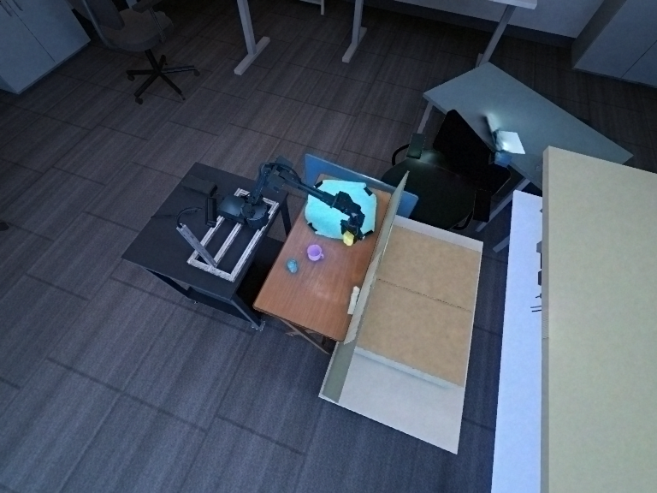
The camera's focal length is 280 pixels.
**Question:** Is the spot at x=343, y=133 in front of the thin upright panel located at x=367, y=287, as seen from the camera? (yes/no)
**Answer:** No.

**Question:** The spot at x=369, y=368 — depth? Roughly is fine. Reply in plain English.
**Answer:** The camera sees the spot at x=369, y=368 at a depth of 3 ft.

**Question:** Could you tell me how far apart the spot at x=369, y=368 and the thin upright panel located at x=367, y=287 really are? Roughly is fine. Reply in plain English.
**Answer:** Straight-line distance, the spot at x=369, y=368 to the thin upright panel located at x=367, y=287: 1 ft.

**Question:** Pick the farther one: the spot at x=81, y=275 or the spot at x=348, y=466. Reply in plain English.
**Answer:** Out of the spot at x=81, y=275 and the spot at x=348, y=466, the one further from the camera is the spot at x=81, y=275.

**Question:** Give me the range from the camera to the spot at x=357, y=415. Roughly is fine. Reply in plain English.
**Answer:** Along the camera's viewing axis, the spot at x=357, y=415 is 5 ft out.

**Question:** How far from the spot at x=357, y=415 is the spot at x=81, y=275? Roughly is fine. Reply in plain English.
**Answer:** The direct distance between the spot at x=81, y=275 and the spot at x=357, y=415 works out to 6 ft.

